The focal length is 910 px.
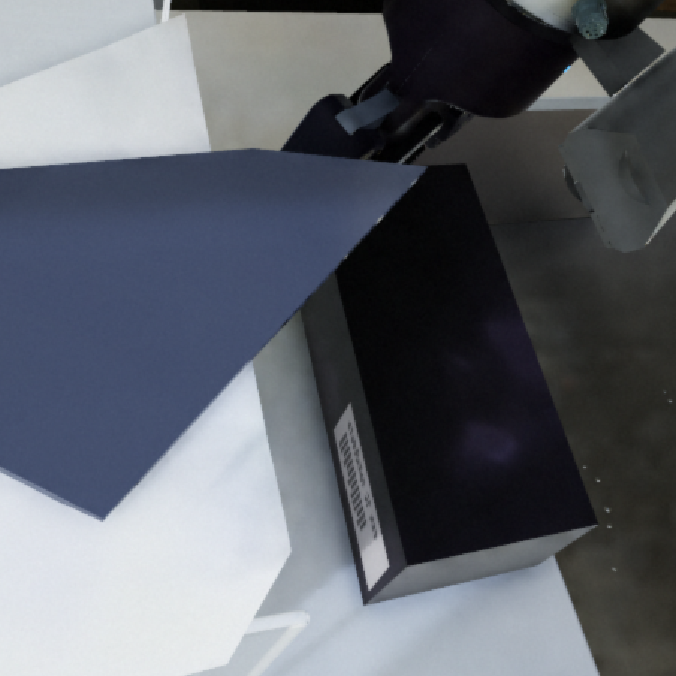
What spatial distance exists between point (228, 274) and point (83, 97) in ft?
0.255

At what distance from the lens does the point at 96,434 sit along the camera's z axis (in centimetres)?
22.6

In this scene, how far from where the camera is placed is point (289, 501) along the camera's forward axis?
0.421 meters

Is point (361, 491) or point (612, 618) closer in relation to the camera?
point (361, 491)

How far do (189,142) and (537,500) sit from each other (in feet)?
0.682

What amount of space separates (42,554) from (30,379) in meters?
0.042

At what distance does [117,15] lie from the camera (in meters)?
0.302

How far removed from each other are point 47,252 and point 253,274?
0.057m

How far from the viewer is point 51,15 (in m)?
0.293

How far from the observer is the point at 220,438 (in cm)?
23.7

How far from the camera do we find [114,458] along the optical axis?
0.224 m

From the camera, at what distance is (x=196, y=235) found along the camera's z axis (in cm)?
26.0

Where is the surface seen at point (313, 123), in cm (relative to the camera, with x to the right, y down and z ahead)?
(-0.9, -8.1, 33.5)

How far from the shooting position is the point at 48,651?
0.665 feet

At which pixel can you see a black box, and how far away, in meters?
(418, 362), 0.401 meters

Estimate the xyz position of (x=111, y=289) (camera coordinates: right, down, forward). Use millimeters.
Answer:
(-61, -14, 245)

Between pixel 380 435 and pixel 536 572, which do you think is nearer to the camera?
pixel 380 435
